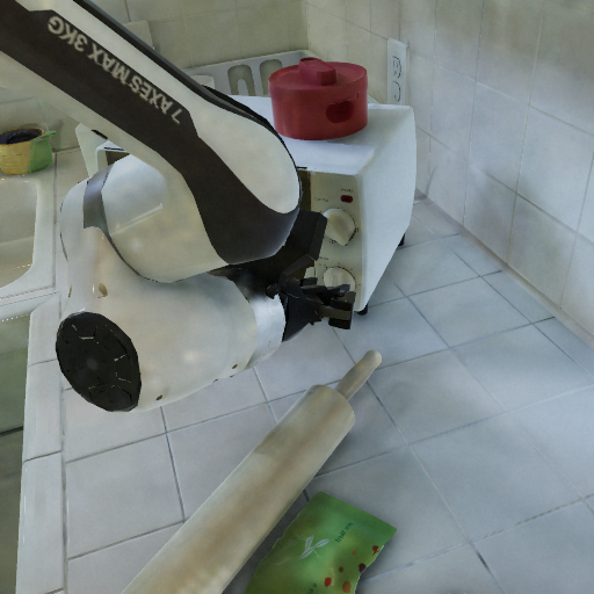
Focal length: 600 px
measured depth of the green packet at pixel (327, 522) (centimetres):
50.6
point-to-point distance the red container at pixel (325, 86)–the wooden rolling pin at pixel (241, 498) (centimetres):
46.5
farther target (the wooden rolling pin at pixel (241, 498), the red container at pixel (325, 86)):
red container
range offset the point at (35, 179) behind the point at (56, 55) (centimetres):
91.6
